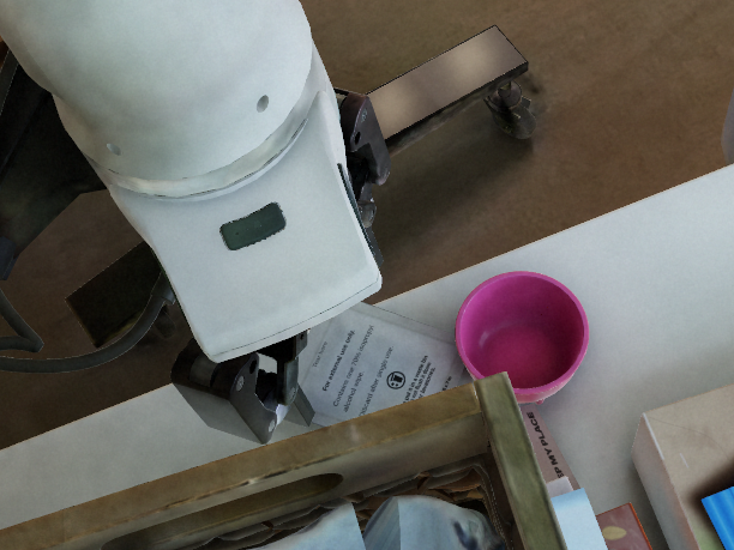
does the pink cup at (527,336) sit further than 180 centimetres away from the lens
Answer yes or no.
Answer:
no
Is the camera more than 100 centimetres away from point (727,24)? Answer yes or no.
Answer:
yes
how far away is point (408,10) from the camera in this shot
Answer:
Approximately 209.1 centimetres.
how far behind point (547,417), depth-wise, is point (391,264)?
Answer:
Point (391,264) sits 120.9 centimetres further back.
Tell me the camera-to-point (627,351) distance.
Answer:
The camera is 74.0 centimetres from point (627,351).
